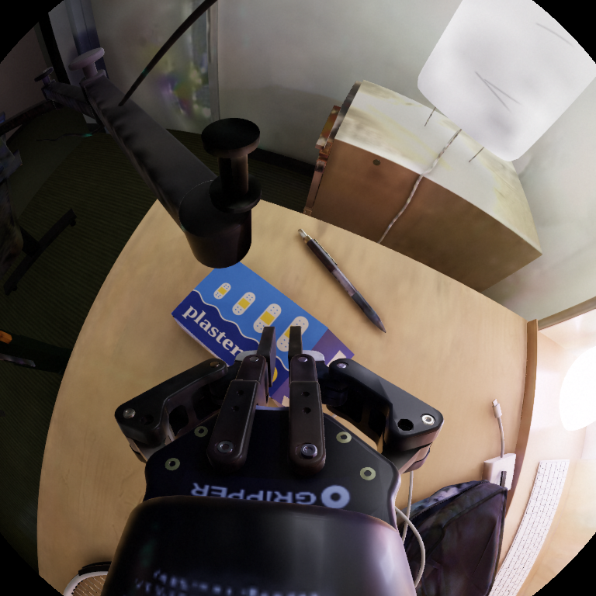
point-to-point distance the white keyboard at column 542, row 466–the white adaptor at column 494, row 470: 11.2 centimetres
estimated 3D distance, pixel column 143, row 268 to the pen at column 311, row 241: 18.0 centimetres
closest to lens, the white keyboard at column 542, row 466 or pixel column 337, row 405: pixel column 337, row 405
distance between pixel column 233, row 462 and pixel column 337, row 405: 6.7 centimetres
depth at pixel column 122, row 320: 21.9 centimetres
